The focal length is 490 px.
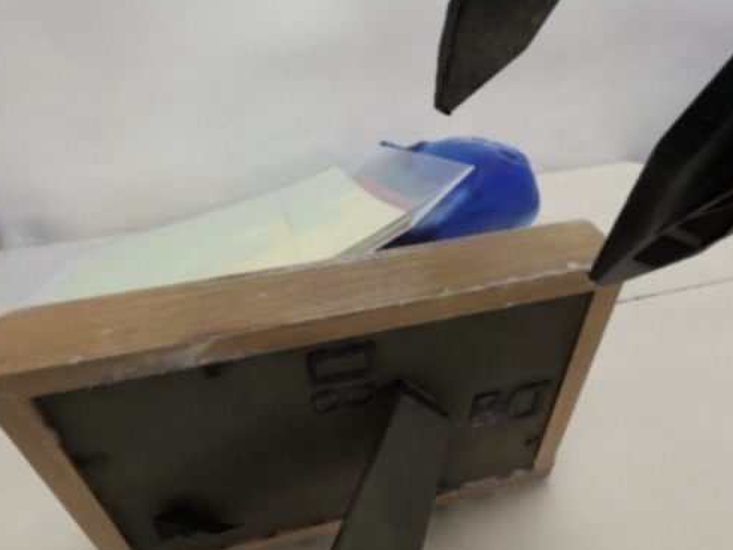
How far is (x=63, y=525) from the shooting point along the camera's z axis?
0.221 meters

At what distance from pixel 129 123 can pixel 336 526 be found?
0.578m

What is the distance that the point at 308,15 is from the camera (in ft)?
1.974

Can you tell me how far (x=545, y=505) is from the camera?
0.208 metres

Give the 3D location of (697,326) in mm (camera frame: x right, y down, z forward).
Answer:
(208, 29, 317)

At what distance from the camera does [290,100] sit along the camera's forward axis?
63.7 centimetres

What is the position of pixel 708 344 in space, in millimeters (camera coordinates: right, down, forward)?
(202, 37, 298)

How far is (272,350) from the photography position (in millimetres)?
129

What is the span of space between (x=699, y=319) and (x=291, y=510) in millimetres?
284

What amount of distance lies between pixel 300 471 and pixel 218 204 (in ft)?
1.817

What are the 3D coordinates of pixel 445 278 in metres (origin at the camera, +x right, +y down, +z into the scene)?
(0.021, -0.001, 0.135)

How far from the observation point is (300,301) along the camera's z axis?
0.424 feet

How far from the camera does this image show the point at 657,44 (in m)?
0.720

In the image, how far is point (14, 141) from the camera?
1.921 ft

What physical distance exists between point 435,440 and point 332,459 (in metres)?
0.037

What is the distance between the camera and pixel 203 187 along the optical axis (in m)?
0.655
